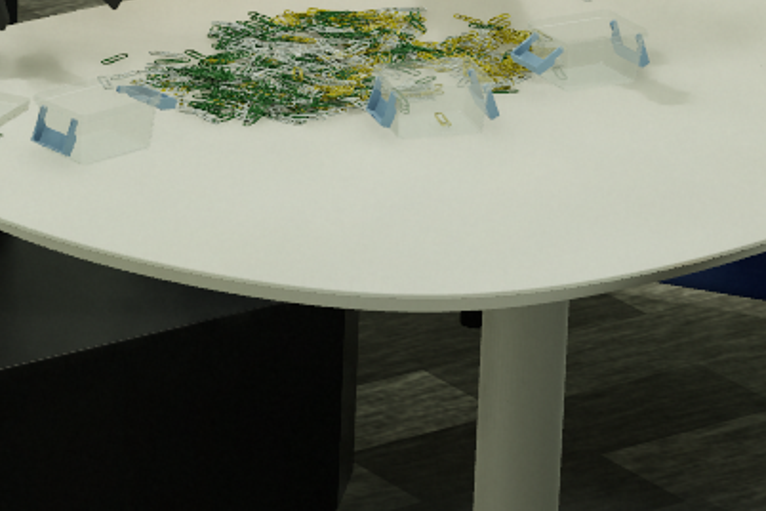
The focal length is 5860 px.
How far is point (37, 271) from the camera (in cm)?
505.0
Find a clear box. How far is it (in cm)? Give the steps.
Pixel: (576, 60)
Edges: (514, 62), (643, 41)
Apparent span = √((643 - 514)² + (62 - 41)²) = 131 px
Actual span ≈ 10.2 cm
Depth = focal length · actual span / apparent span = 5860 · 10.2 / 131 = 456.3 cm
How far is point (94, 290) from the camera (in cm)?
501.5
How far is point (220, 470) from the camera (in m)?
5.020
